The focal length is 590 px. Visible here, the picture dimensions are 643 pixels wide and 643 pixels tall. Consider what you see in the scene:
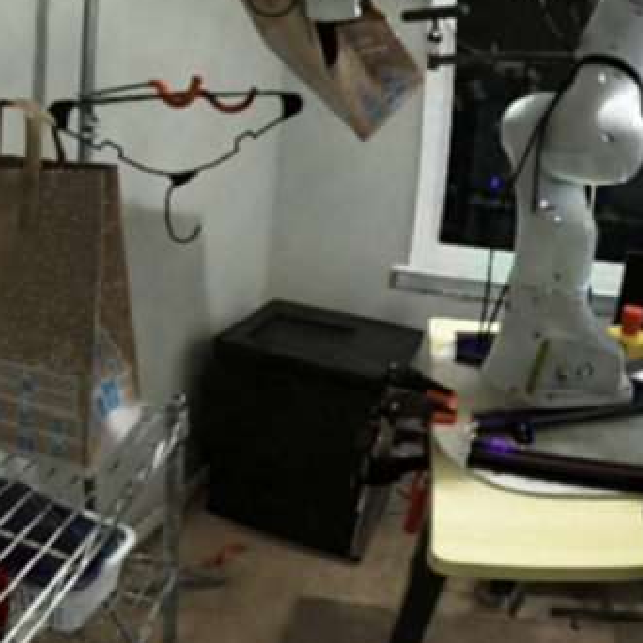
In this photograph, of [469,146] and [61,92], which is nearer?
[61,92]

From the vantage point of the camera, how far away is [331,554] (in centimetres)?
193.8

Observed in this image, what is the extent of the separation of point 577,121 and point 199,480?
1.92m

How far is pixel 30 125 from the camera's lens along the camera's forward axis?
57.5 cm

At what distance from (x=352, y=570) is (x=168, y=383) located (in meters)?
0.87

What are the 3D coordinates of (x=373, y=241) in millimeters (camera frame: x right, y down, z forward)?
(197, -293, 2193)

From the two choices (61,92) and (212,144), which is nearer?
(61,92)

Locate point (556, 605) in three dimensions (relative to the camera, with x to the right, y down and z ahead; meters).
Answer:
(0.779, 0.958, 1.714)

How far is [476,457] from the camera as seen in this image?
65.2 cm

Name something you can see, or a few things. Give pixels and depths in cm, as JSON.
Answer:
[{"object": "brown paper bag", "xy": [55, 315], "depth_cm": 59.7}, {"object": "black clothes hanger", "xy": [292, 103], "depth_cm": 88.7}]

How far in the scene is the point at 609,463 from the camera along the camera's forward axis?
61.9cm

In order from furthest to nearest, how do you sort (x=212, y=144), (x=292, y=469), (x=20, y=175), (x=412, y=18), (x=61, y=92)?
(x=292, y=469)
(x=212, y=144)
(x=412, y=18)
(x=61, y=92)
(x=20, y=175)

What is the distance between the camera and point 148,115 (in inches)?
55.08

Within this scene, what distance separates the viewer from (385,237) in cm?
217.6

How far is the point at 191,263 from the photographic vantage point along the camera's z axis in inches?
70.18

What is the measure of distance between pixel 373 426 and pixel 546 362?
26.4 centimetres

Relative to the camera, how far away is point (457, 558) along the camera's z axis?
526 mm

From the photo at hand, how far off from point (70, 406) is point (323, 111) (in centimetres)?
173.9
